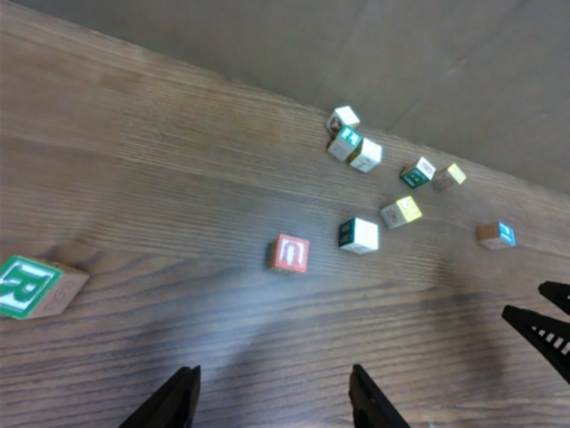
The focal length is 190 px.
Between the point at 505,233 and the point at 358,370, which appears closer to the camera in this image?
the point at 358,370

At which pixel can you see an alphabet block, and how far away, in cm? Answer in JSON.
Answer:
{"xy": [28, 298], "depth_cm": 11.5}

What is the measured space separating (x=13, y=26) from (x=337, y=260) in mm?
430

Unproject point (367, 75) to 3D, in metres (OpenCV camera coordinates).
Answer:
(0.113, -0.191, 0.263)

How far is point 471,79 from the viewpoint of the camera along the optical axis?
0.845 ft

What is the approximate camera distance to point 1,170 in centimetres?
15.6

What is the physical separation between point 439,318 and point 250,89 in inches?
15.48

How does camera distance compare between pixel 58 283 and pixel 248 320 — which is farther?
pixel 248 320

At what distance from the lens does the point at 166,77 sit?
0.239m

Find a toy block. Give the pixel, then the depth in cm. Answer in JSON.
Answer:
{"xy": [349, 235], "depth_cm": 21.2}

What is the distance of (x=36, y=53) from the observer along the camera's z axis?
7.85 inches

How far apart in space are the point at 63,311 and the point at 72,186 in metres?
0.102

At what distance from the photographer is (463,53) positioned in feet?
0.763

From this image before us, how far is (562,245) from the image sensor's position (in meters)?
0.391

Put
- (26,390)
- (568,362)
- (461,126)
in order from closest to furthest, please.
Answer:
(26,390), (568,362), (461,126)

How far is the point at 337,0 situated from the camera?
199 mm

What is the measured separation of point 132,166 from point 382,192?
1.022ft

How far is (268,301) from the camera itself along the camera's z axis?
0.601 feet

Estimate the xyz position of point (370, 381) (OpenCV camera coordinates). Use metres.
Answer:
(0.033, 0.065, 0.074)
